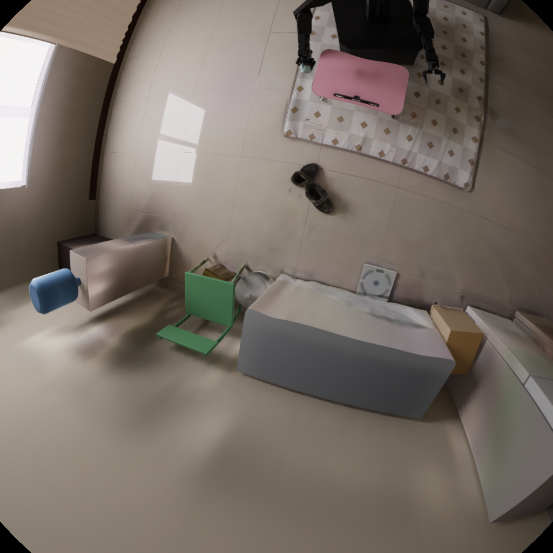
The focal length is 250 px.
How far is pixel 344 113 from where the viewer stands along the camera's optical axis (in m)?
1.529

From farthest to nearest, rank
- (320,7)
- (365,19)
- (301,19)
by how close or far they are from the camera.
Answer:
(320,7)
(365,19)
(301,19)

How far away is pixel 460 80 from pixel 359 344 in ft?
6.862

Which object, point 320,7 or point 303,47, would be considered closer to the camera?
point 303,47

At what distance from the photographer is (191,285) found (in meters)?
1.751

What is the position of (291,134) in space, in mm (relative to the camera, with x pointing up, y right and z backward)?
(1038, 113, -1667)

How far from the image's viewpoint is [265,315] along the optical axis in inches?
51.97

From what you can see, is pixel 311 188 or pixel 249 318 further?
pixel 311 188

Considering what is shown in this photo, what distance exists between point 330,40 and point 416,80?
2.399 ft

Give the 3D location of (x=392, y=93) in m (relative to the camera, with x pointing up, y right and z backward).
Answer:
(1.146, 0.724, -1.188)

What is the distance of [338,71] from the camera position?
1.232 metres

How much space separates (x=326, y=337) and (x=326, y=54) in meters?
1.780

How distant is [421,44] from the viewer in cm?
100.1

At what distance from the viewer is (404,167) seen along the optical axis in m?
1.523

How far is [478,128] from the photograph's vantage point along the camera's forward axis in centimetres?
123.9

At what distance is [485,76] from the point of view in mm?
1061

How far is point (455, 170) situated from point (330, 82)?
3.495 feet
